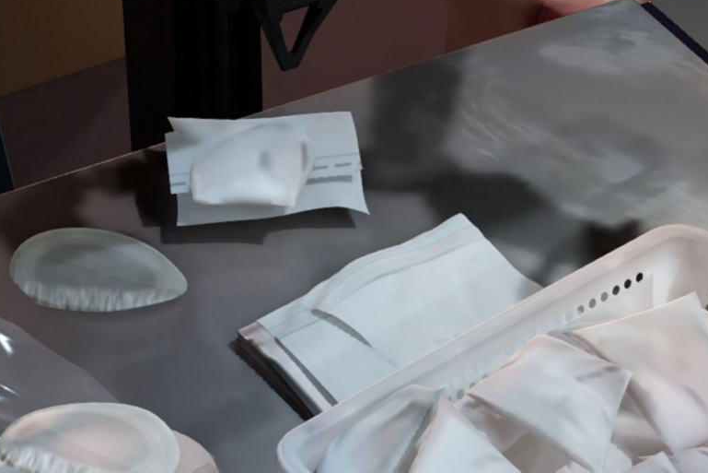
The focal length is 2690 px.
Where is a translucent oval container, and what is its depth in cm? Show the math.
Position in the image: (82, 261)
Edges: (10, 269), (178, 269)
Size in the image = 178 - 10 = 168 px
True size ≈ 13.2 cm
Distance from the camera = focal length · true size / size in the image = 2690 · 13.2 / 168 = 211.4 cm
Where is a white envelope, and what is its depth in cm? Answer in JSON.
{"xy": [337, 182], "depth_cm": 216.9}
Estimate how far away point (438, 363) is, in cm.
185.8
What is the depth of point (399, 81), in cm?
232.7
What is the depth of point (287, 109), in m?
2.29
